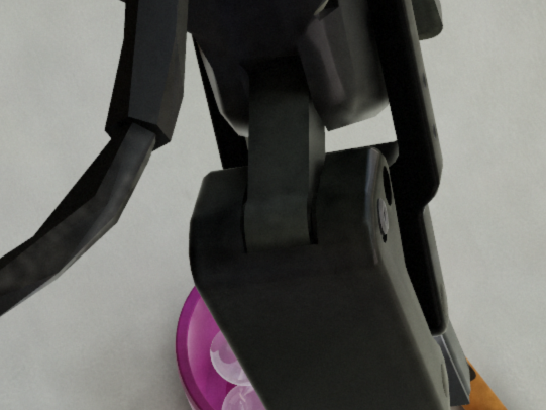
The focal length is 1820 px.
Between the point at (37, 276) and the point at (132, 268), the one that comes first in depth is the point at (37, 276).
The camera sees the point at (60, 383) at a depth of 48.7 cm.
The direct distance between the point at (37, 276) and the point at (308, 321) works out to 7.8 cm.
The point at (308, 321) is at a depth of 26.0 cm.
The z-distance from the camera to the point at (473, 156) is 53.6 cm.
